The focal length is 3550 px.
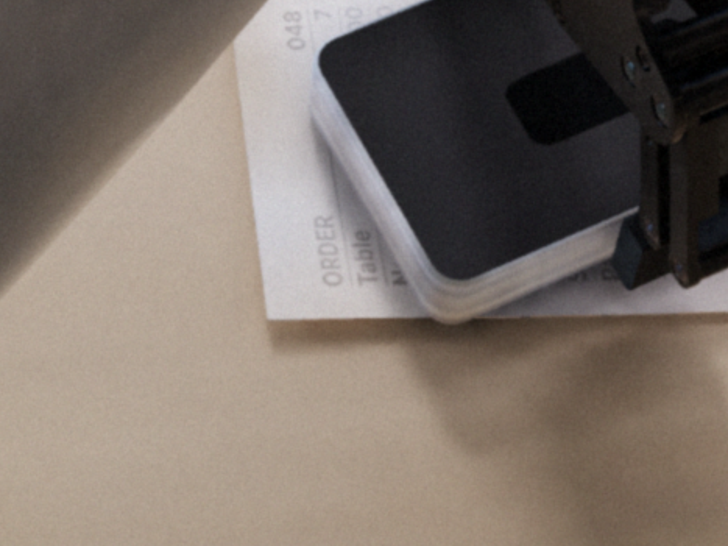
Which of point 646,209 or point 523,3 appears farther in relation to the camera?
point 523,3

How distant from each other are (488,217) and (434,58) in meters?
0.036

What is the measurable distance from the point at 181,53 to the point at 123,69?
0.011 m

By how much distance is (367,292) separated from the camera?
2.231 feet

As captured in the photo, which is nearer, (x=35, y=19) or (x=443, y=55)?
(x=35, y=19)

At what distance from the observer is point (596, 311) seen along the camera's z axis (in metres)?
0.683

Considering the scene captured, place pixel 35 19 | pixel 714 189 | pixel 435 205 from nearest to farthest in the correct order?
pixel 35 19
pixel 714 189
pixel 435 205

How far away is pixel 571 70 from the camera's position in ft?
2.249

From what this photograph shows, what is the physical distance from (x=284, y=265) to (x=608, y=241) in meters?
0.062

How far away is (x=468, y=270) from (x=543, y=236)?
0.053 ft

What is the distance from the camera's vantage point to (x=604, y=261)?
2.258 ft

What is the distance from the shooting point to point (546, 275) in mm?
677

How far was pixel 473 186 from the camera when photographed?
672mm

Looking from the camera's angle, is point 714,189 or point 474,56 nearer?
point 714,189

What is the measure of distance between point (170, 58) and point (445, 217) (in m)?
0.350

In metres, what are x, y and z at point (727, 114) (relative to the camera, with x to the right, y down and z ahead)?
(0.063, -0.027, 0.615)

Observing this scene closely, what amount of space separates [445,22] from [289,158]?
0.040m

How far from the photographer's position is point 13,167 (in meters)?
0.301

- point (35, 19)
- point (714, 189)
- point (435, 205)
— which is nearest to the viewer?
point (35, 19)

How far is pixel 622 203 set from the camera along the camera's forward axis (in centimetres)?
67.3

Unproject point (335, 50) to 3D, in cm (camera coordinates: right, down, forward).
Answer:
(-0.5, -4.3, 68.4)

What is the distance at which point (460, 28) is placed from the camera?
0.688 metres

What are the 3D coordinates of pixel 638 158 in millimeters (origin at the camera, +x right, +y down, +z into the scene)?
(53, -22, 678)
